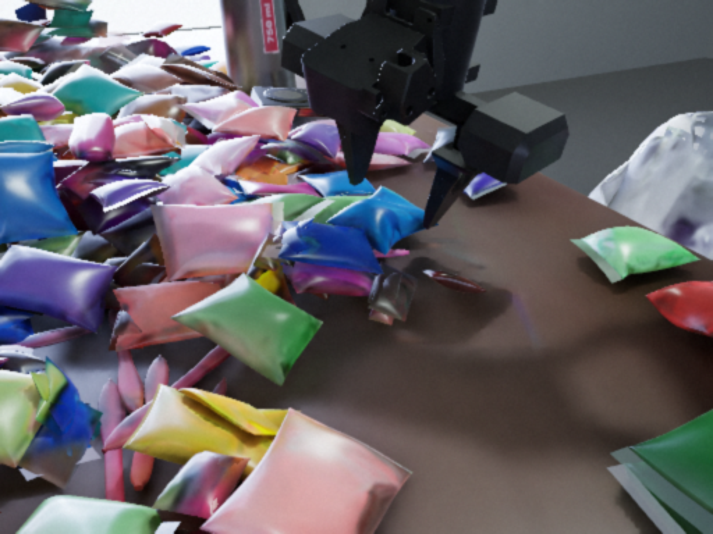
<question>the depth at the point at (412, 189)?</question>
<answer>569 mm.</answer>
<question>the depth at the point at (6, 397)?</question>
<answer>287 mm.</answer>
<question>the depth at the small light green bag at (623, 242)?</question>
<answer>428 mm.</answer>
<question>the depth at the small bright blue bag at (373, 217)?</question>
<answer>452 mm.</answer>
